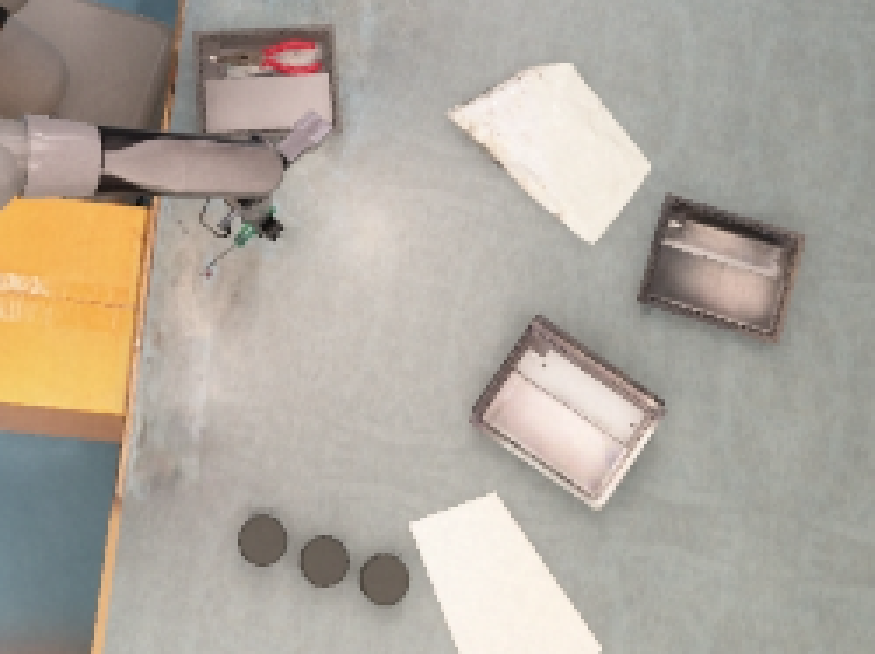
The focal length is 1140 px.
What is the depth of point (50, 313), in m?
1.731
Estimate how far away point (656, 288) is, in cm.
171.2
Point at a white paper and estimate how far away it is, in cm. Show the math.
Pixel: (505, 613)
Opposite edges: (451, 627), (559, 584)
Apparent size = sqrt((559 - 451)**2 + (627 - 584)**2) = 116 px
Actual size ~ 16.4 cm
Depth = focal length * actual size / apparent size = 1140 * 16.4 / 116 = 161.2 cm
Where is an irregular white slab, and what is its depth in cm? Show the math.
Pixel: (603, 169)
Opposite edges: (497, 84), (629, 200)
Apparent size = sqrt((629 - 497)**2 + (200 - 84)**2) = 176 px
Actual size ~ 27.2 cm
Depth = focal length * actual size / apparent size = 1140 * 27.2 / 176 = 176.2 cm
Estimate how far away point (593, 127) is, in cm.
177.9
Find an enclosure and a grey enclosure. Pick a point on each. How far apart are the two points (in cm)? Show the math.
Enclosure: at (743, 271), depth ~ 171.6 cm
Grey enclosure: at (572, 407), depth ~ 164.0 cm
Difference in the image plane ~ 33.4 cm
Depth difference = 171.6 - 164.0 = 7.6 cm
Straight-line distance = sqrt(difference in the image plane**2 + depth difference**2) = sqrt(33.4**2 + 7.6**2) = 34.3 cm
